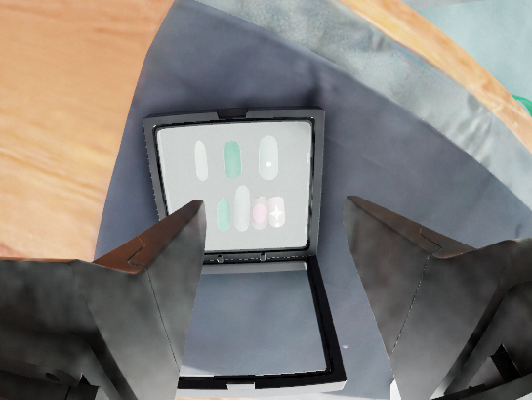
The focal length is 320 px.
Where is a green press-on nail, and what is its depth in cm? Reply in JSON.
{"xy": [233, 152], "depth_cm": 15.9}
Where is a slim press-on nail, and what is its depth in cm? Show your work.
Pixel: (199, 159)
Edges: (199, 140), (203, 180)
Size in the image = sqrt((203 - 199)^2 + (180 - 140)^2) = 40 px
Actual size ≈ 2.1 cm
Depth = focal length * actual size / size in the image = 320 * 2.1 / 40 = 16.8 cm
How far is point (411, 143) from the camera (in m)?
0.17
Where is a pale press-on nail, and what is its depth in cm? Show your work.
Pixel: (266, 170)
Edges: (268, 134), (268, 179)
Size in the image = 179 - 134 = 45 px
Actual size ≈ 2.4 cm
Depth = focal length * actual size / size in the image = 320 * 2.4 / 45 = 17.1 cm
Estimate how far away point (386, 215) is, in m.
0.09
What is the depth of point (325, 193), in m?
0.18
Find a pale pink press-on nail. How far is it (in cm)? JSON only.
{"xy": [274, 209], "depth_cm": 17.5}
